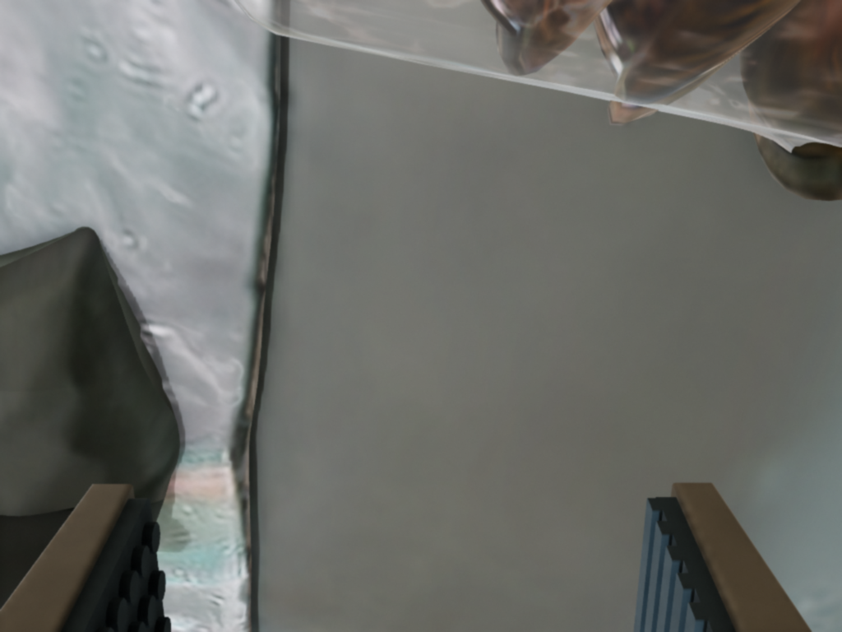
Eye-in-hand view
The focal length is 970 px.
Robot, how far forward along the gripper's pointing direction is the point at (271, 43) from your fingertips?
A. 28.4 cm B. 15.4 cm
B
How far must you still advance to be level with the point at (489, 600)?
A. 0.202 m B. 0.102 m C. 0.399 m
A
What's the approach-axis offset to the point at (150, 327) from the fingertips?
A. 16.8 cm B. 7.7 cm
A
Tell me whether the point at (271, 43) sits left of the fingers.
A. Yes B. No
A
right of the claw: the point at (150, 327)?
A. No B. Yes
A
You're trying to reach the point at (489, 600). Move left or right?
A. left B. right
B
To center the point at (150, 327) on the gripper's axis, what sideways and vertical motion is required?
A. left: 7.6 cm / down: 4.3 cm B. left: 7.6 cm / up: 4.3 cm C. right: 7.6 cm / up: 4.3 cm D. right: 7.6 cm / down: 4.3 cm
A
